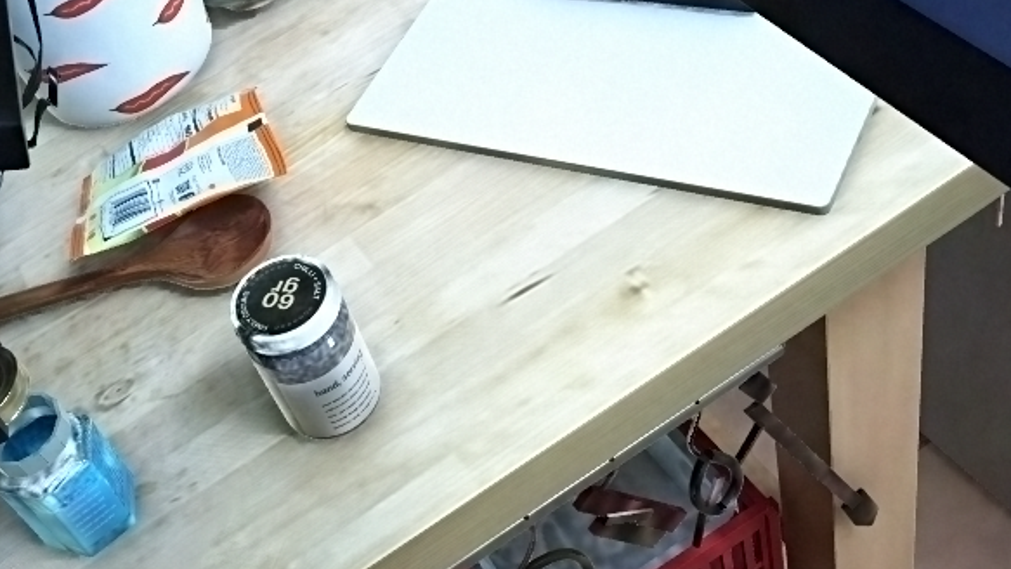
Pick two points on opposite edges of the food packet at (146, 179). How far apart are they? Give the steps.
True size ≈ 13.5 cm
Opposite edges: (79, 208), (270, 126)
Size in pixels = √((270 − 79)² + (208 − 126)²) = 208 px
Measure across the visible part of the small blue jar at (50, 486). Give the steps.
True size ≈ 5.7 cm
Opposite edges: (20, 516), (104, 437)
Size in pixels = √((104 − 20)² + (516 − 437)²) = 115 px
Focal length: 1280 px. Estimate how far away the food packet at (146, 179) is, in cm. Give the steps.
Distance from the camera = focal length × true size ÷ size in pixels = 1280 × 13.5 ÷ 208 = 83.1 cm
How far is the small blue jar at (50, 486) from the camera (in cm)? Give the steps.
Distance from the camera = focal length × true size ÷ size in pixels = 1280 × 5.7 ÷ 115 = 63.4 cm
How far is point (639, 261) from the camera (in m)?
0.670
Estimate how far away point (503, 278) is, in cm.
68.9
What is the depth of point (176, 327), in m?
0.739
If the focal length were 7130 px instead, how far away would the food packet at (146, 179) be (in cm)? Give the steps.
Distance from the camera = focal length × true size ÷ size in pixels = 7130 × 13.5 ÷ 208 = 462.8 cm
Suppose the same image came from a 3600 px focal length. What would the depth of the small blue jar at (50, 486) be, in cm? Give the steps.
Distance from the camera = focal length × true size ÷ size in pixels = 3600 × 5.7 ÷ 115 = 178.4 cm
